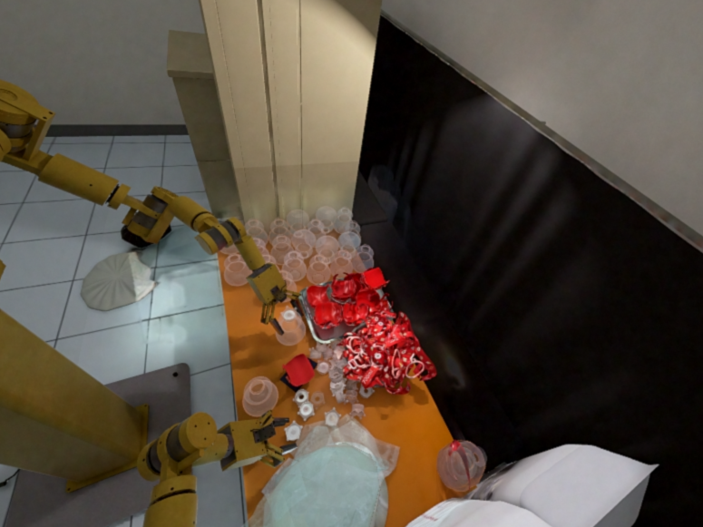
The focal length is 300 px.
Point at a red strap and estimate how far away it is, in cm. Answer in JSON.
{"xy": [406, 354], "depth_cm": 102.2}
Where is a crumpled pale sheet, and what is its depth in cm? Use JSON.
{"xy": [115, 272], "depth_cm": 140.4}
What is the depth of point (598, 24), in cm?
70.0
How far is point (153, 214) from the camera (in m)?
0.865
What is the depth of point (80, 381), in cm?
76.7
